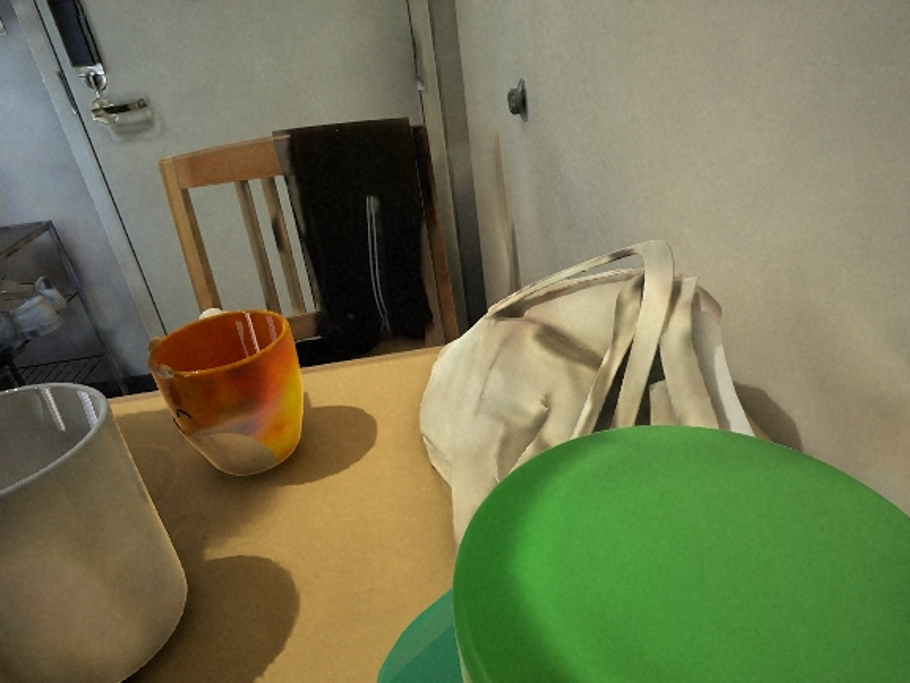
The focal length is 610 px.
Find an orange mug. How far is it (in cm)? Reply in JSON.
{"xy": [226, 358], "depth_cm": 43.7}
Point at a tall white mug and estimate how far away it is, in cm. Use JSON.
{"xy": [46, 473], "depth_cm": 23.3}
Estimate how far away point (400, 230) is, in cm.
108.4
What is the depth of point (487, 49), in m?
1.244
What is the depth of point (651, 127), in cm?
50.7
